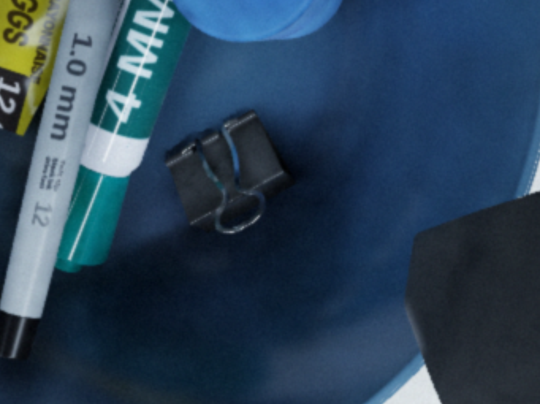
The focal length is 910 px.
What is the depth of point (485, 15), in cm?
16.3
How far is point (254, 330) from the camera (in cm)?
19.3
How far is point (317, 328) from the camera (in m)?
0.179
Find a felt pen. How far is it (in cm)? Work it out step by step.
Location: (30, 244)
Edge pixels: (33, 153), (79, 164)
Apparent size = √((79 - 33)² + (164 - 153)²) = 47 px
Real size ≈ 1.0 cm
Distance = focal length × real size / apparent size = 910 × 1.0 / 47 = 19.4 cm
